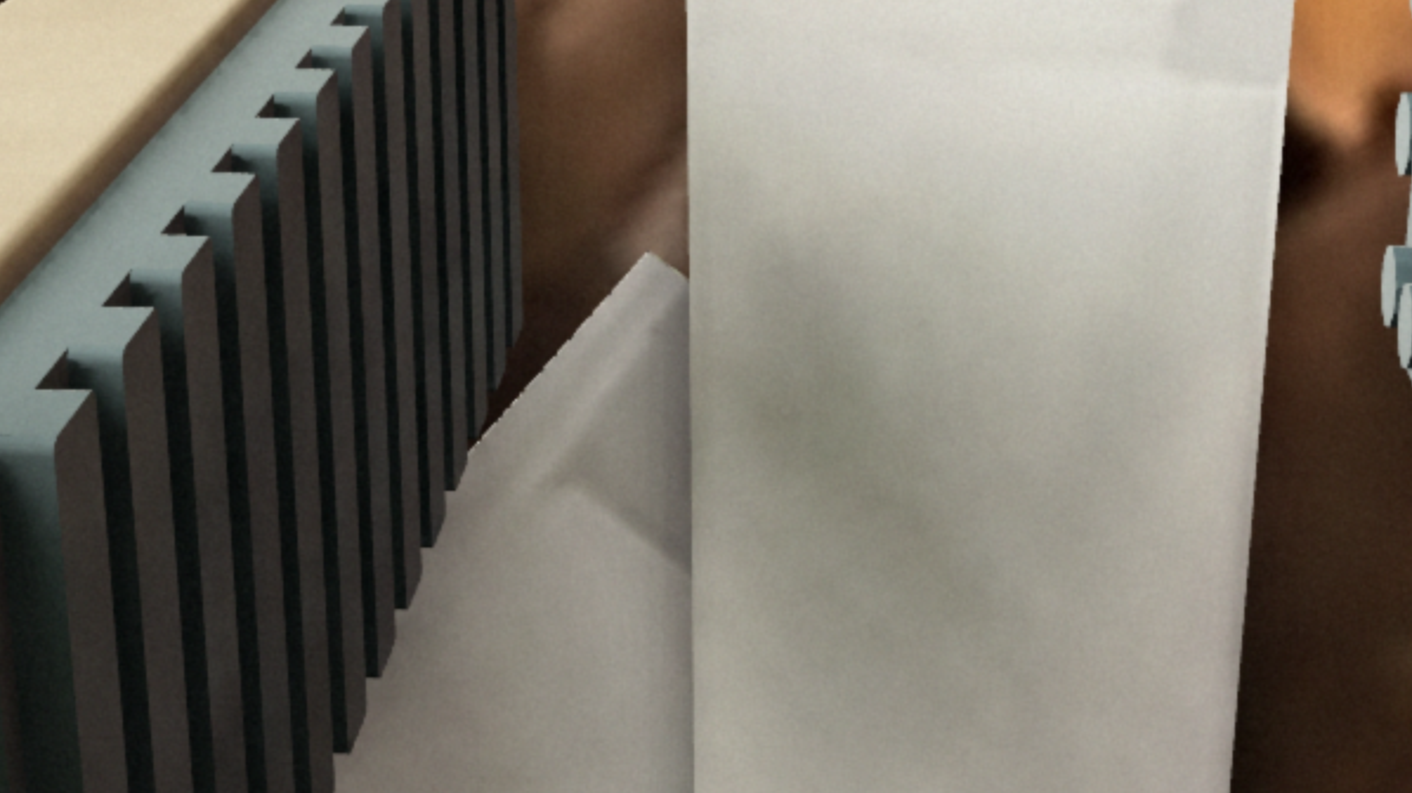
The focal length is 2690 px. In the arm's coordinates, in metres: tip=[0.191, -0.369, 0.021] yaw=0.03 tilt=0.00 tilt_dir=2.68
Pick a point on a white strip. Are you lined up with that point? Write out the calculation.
White strip: pixel (1040, 404)
Where the gripper would land: (958, 51)
Offset right in the picture ≈ 0.005 m
Offset up in the picture ≈ -0.015 m
Picture right, in the arm's axes = (cos(yaw), sin(yaw)) = (cos(0.03), sin(0.03)) = (1.000, 0.030)
Picture up, in the arm's axes = (-sin(yaw), cos(yaw)) = (-0.030, 1.000)
Move = offset right * picture right + offset up * picture up = 0.005 * (1.000, 0.030) + (-0.015) * (-0.030, 1.000) = (0.005, -0.015) m
Goal = tip + move = (0.191, -0.369) + (0.005, -0.015) = (0.196, -0.384) m
Distance to move = sqrt(0.005^2 + (-0.015)^2) = 0.016 m
Lined up (within 0.02 m)? 0.016 < 0.02, so yes
